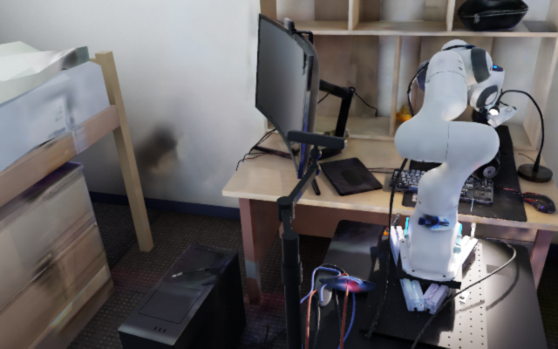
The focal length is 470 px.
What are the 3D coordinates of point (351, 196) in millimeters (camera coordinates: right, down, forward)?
(269, 82, 1731)

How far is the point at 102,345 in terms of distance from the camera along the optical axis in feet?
6.917

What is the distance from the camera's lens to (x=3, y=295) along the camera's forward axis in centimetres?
171.4

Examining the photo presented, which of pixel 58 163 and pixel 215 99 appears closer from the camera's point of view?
pixel 58 163

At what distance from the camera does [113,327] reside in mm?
2202

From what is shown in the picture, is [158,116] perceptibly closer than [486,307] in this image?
No

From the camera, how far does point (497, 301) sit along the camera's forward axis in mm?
1273

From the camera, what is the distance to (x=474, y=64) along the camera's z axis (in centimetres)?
134.8

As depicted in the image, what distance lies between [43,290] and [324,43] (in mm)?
1653

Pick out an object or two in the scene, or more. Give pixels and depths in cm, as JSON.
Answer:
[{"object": "black desk mat", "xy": [513, 200], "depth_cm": 165.3}, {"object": "black computer monitor", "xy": [297, 74], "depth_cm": 164.6}, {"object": "black gooseneck stand", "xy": [529, 172], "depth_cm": 178.7}]

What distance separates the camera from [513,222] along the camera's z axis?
155.2 centimetres

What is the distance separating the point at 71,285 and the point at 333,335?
1371 mm

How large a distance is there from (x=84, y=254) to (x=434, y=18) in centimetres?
189.4

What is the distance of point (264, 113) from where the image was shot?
2.120m

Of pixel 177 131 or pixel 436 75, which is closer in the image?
pixel 436 75

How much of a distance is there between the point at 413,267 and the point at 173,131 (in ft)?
6.172

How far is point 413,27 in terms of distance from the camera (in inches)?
77.78

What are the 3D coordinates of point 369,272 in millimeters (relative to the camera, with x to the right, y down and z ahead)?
(270, 293, 1400)
